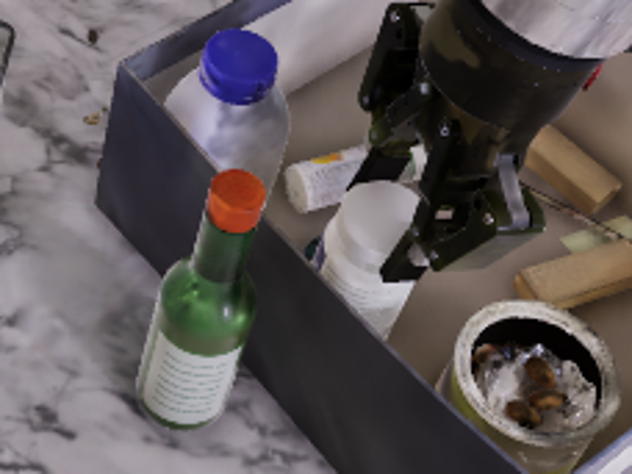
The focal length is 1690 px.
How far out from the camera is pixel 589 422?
2.841 feet

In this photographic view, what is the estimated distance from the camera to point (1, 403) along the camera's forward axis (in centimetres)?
87.0

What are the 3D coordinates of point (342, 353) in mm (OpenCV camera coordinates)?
(12, 57, 829)

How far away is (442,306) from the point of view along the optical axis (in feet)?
3.170

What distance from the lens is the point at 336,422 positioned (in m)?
0.865

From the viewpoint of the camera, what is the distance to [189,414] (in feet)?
2.841

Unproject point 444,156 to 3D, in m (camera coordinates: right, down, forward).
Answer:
(0.058, -0.037, 0.778)

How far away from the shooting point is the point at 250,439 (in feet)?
2.921

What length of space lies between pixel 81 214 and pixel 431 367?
0.702 feet

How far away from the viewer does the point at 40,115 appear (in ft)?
3.258

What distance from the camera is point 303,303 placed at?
83.5 centimetres

